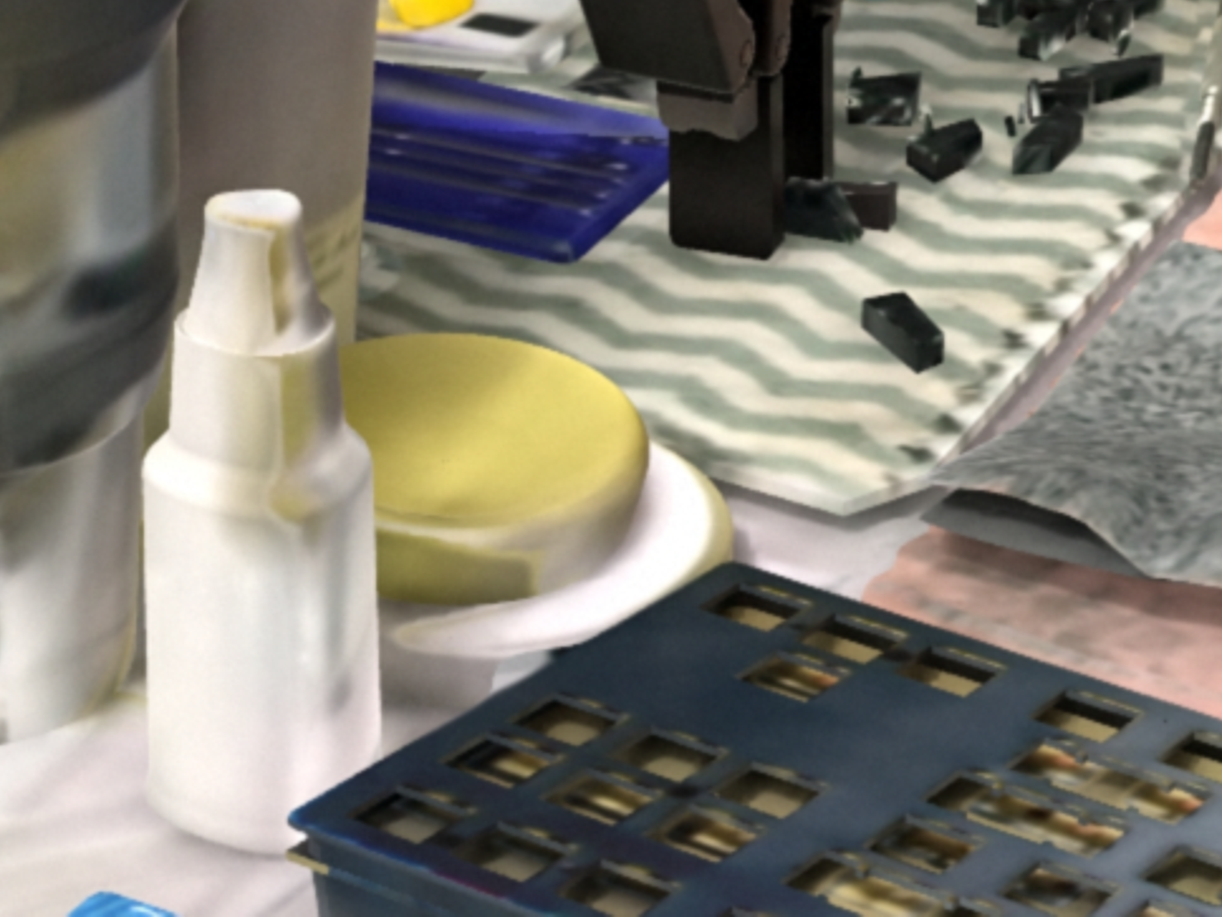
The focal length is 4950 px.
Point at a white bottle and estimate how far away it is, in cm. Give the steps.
Position in the image: (278, 713)
Opposite edges: (143, 523), (373, 519)
Size in the image = √((373 − 143)² + (523 − 519)²) = 230 px
Real size ≈ 3.6 cm
Depth = focal length × real size ÷ size in the image = 4950 × 3.6 ÷ 230 = 77.5 cm
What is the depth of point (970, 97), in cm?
103.5
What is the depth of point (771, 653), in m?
0.811
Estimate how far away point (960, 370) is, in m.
0.926
